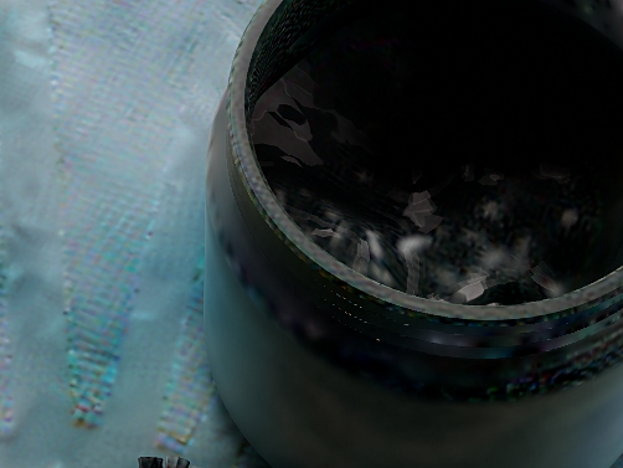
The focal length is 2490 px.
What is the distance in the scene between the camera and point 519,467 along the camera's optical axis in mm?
436

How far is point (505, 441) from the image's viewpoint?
1.394 ft

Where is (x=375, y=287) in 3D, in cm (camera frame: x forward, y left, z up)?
(39.7, -1.0, -0.9)

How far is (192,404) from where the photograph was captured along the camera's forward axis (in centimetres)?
47.1

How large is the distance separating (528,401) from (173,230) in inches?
4.10

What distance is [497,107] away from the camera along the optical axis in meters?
0.458

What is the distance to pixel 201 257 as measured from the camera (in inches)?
19.20

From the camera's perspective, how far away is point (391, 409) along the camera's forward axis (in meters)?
0.417

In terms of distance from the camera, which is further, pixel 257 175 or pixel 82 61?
pixel 82 61

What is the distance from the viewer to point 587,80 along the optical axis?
0.458 meters

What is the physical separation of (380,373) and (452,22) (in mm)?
83

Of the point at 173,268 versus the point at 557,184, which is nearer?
the point at 557,184

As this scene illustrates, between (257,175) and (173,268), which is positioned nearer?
(257,175)

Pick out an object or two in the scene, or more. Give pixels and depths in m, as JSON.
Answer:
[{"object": "dark green jar", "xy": [408, 164], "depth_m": 0.462}]

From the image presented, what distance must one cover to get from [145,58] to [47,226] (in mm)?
45

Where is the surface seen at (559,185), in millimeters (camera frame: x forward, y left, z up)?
(452, -45, 9)

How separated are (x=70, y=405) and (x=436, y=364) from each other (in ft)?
0.300

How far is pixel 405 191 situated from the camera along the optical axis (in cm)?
45.7
